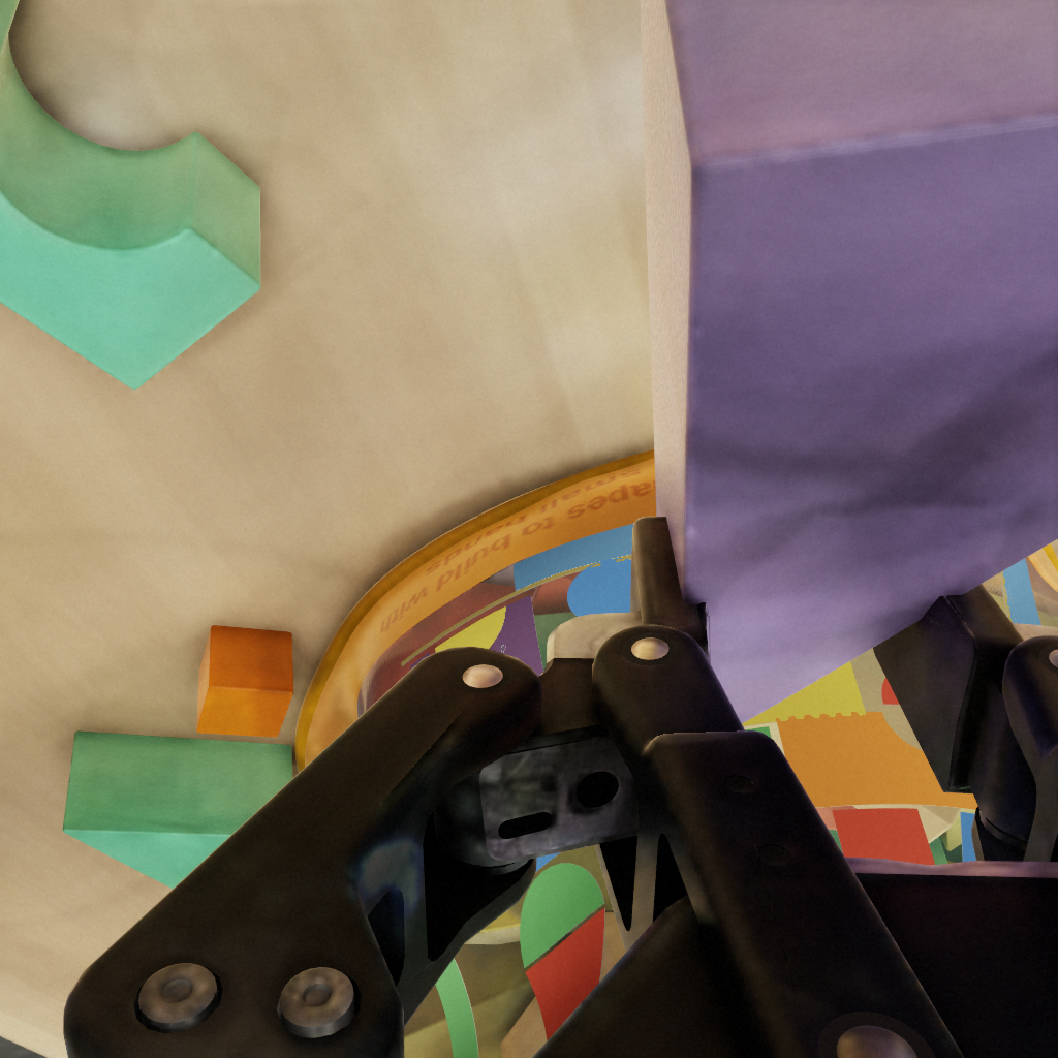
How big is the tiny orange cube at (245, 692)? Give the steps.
Physical size: about 3.3 cm
Edges: (243, 735), (249, 628)
Size in pixels = sqrt((249 - 243)^2 + (735 - 628)^2) = 107 px
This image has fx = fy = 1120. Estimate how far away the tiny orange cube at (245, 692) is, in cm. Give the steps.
Distance from the camera = focal length * physical size / size in pixels = 1120 * 3.3 / 107 = 34.5 cm
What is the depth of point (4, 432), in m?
0.276
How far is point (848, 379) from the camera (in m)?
0.095
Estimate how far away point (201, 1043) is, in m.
0.075
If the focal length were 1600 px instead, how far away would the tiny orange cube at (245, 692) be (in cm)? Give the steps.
Distance from the camera = focal length * physical size / size in pixels = 1600 * 3.3 / 107 = 49.3 cm
